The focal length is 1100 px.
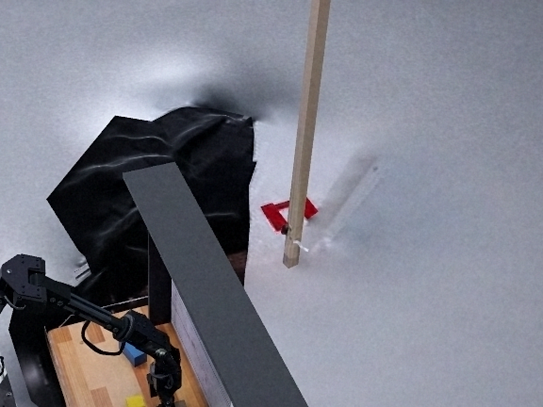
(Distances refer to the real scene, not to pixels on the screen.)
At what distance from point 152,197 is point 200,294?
0.780 ft

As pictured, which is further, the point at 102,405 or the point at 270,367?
the point at 102,405

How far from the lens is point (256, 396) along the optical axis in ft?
5.040

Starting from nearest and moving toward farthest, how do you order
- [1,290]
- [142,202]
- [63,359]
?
[1,290] → [142,202] → [63,359]

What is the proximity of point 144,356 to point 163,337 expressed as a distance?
232 mm

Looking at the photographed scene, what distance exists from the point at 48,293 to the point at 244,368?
365 mm

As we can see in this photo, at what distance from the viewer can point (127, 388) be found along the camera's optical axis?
6.697 ft

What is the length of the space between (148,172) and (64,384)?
45.5 centimetres

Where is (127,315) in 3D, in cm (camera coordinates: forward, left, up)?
(183.3, 24.1, -18.7)

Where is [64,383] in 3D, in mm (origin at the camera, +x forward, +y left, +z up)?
(2040, 386, -337)

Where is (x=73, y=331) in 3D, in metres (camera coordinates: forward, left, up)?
(2.139, 0.388, -0.250)

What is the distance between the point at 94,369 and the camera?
2.070 metres

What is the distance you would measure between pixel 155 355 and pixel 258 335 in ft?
0.986

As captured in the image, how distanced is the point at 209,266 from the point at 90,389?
46.4 cm

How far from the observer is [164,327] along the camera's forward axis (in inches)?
85.05

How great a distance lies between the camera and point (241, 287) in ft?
5.551

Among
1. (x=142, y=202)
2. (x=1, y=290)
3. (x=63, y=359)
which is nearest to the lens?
(x=1, y=290)

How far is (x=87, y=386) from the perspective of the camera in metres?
2.039

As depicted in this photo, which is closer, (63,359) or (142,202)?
(142,202)

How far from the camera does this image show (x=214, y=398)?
1.968m

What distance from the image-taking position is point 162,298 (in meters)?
2.114

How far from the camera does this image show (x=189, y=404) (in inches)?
79.61

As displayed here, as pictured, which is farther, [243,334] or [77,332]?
[77,332]
